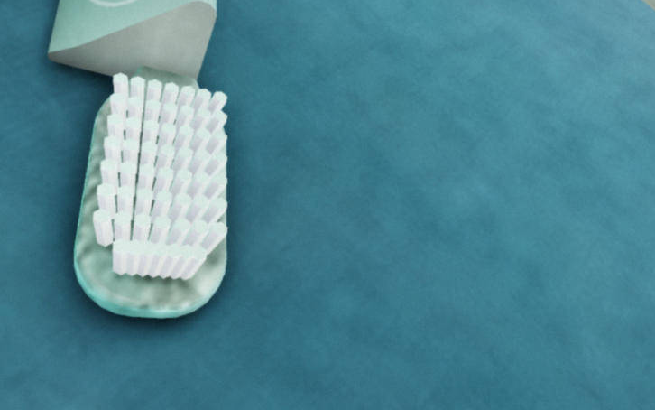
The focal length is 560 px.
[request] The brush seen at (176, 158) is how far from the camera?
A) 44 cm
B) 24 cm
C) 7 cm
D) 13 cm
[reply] D)
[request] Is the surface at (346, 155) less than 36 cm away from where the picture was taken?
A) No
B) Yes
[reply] B)
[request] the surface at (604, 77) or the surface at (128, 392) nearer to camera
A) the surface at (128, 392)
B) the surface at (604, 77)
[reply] A)
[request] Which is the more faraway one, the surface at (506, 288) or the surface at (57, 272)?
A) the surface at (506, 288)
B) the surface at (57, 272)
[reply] A)
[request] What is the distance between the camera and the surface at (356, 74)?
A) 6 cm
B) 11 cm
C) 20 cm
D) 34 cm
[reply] C)
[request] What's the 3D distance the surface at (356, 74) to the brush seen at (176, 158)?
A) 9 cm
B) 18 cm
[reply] A)
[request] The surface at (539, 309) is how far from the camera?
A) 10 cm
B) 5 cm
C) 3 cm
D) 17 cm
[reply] D)
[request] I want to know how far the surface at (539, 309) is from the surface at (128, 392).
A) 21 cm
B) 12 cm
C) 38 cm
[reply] B)
